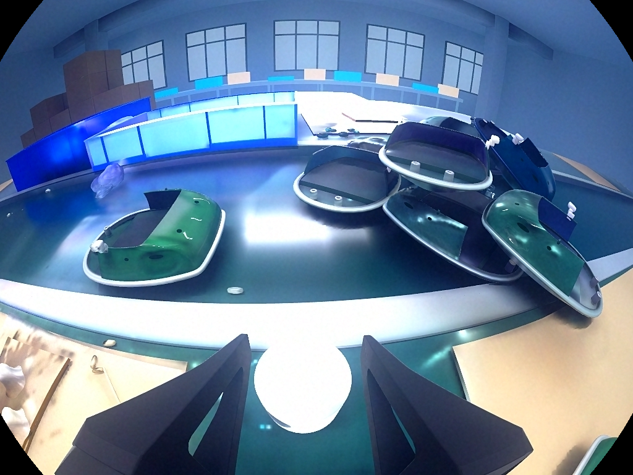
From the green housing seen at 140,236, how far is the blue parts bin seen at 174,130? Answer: About 34.0 cm.
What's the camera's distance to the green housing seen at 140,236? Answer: About 24.2 cm.
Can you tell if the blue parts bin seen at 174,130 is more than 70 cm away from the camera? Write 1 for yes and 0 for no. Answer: 0
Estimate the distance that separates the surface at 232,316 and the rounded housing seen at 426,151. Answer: About 30.1 cm.
